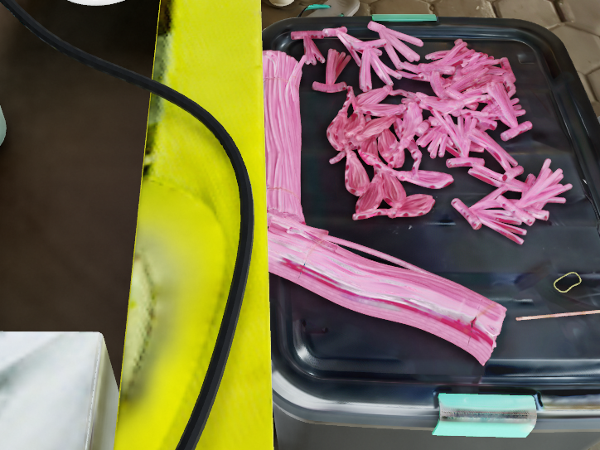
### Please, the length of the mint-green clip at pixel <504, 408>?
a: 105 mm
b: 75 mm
a

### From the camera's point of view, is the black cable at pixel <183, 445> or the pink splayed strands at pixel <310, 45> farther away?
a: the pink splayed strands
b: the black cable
a

